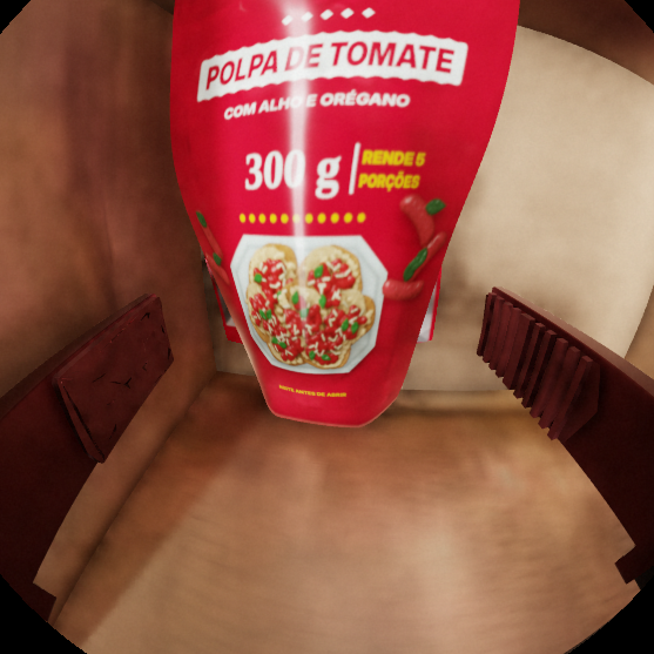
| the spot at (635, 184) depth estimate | 8.1 centimeters |
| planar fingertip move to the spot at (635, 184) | Right: 16.0 centimeters, up: 6.3 centimeters |
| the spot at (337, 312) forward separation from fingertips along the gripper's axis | 1.0 centimeters |
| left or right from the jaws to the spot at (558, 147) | Right |
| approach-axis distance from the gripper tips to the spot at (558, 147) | 2.9 centimeters |
